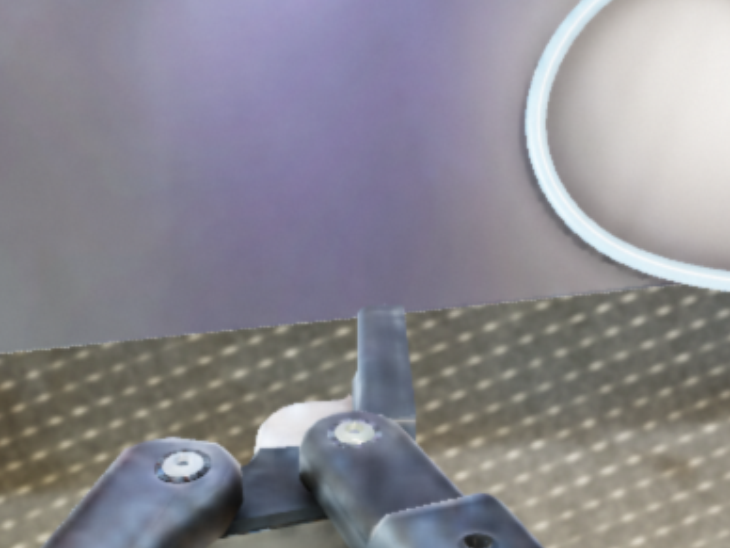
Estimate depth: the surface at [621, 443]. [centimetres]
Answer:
102.7 centimetres
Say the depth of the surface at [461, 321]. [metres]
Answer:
1.013 metres
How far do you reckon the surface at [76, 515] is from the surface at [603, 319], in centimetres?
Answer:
94.6 centimetres
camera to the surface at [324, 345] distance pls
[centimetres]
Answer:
100.7 centimetres
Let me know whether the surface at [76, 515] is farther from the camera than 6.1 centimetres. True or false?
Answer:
true
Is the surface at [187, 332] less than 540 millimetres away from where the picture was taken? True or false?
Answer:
true
